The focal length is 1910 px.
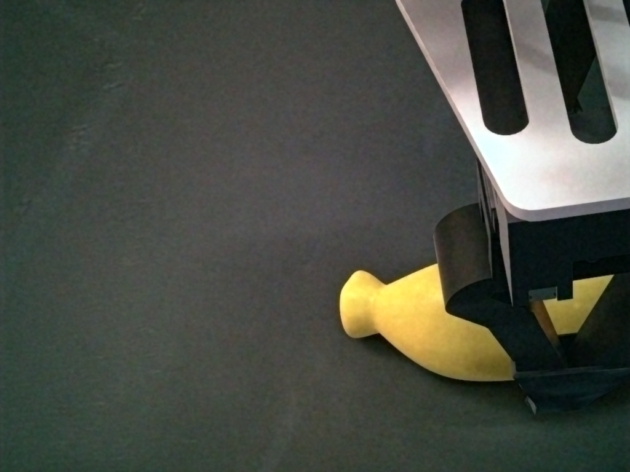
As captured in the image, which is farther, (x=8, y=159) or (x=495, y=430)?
(x=8, y=159)

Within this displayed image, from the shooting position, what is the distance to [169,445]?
1.545 ft

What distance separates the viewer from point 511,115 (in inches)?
13.79

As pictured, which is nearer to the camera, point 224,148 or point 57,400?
point 57,400

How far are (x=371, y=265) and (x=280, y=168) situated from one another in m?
0.045

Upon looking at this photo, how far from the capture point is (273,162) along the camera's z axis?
0.528 m

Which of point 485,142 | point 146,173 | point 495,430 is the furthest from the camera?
point 146,173

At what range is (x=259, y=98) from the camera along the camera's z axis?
0.545m

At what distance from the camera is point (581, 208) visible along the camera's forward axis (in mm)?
316

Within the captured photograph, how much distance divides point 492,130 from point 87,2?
26.1 cm

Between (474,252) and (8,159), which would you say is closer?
(474,252)

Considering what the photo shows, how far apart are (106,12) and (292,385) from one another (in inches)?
6.19

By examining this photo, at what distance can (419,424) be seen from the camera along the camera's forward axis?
46.4cm

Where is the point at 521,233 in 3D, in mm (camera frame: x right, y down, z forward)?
(34, 0, 320)

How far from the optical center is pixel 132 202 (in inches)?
20.72

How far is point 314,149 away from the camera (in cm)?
52.9

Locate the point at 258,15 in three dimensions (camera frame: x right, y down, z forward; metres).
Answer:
(-0.017, -0.065, 0.568)

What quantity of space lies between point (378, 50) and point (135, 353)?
0.121m

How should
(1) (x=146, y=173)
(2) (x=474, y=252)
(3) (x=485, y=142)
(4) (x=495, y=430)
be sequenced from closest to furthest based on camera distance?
(3) (x=485, y=142) → (2) (x=474, y=252) → (4) (x=495, y=430) → (1) (x=146, y=173)

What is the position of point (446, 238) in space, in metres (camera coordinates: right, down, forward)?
(0.025, 0.001, 0.368)

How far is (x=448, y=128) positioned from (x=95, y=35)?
0.117 metres

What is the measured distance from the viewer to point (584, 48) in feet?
1.441

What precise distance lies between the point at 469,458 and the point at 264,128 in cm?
12.7
